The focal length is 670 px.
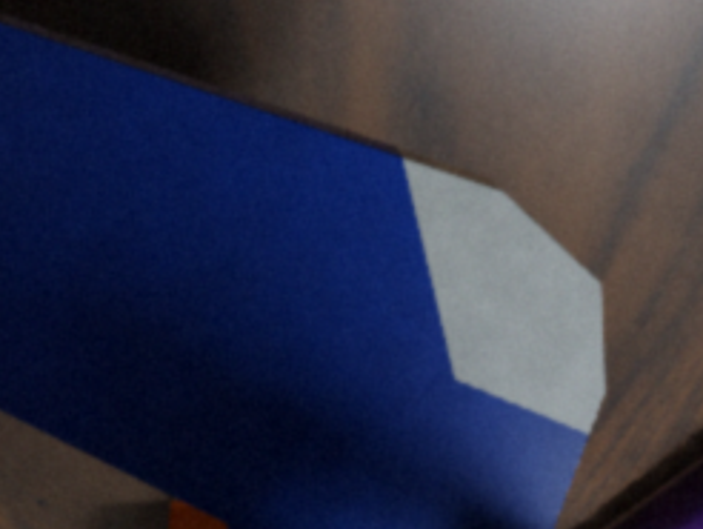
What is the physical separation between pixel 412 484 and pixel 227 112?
58mm

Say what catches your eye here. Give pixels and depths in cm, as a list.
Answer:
- blue sock cutout (135, 193): 8.3 cm

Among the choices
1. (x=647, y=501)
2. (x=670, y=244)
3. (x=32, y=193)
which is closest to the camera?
(x=32, y=193)

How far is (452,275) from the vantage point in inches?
3.41

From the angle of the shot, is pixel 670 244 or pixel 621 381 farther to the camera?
pixel 621 381

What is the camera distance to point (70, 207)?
8.3 centimetres

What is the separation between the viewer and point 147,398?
92mm

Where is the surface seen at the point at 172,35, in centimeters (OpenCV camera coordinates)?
(-3.5, -4.4, 13.5)

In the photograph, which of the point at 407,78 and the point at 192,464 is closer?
the point at 192,464

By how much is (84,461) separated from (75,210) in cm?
20.9

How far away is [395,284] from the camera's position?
0.087 metres

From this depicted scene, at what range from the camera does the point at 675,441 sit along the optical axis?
0.962 ft

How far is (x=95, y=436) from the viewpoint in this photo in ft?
0.306

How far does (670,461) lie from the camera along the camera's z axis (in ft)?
1.014

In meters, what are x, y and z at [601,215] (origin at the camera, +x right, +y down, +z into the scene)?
(0.067, -0.012, 0.183)

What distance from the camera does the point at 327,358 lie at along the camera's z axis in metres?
0.090

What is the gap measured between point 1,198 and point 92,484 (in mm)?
227
